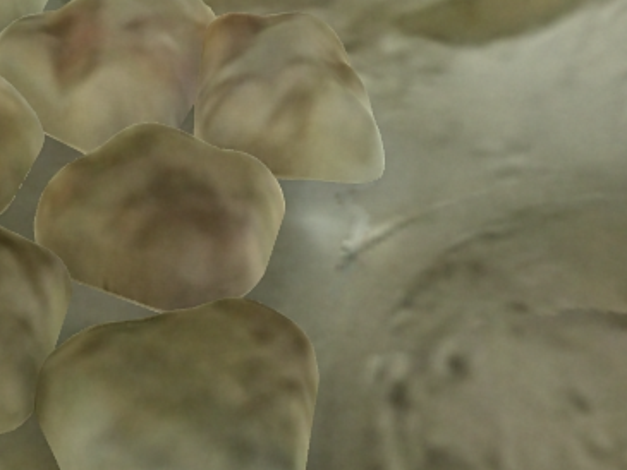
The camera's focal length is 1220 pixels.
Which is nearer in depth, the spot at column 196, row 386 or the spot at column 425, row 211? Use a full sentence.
Weighing the spot at column 196, row 386 against the spot at column 425, row 211 for camera distance, the nearer is the spot at column 196, row 386.

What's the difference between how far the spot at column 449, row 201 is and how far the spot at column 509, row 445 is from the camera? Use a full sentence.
The spot at column 449, row 201 is more remote from the camera than the spot at column 509, row 445 by 4.8 cm.

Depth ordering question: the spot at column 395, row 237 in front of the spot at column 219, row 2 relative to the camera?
Yes

